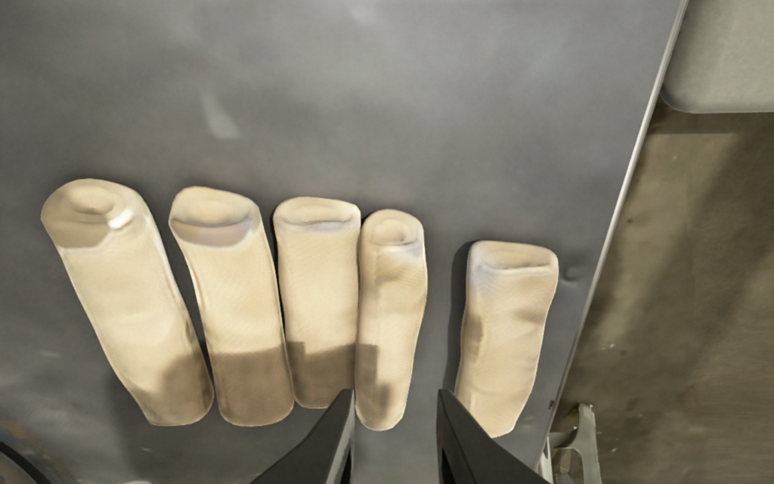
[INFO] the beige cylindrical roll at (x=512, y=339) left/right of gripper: right
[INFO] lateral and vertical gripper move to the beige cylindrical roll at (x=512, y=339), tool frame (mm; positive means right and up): (42, -18)
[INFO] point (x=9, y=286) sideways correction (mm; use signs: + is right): -141
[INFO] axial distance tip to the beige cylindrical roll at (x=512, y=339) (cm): 5.7
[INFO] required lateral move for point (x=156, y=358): left
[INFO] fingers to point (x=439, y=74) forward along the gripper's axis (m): 0.049
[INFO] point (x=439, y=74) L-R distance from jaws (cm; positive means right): 1.2
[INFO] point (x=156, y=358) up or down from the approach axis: down
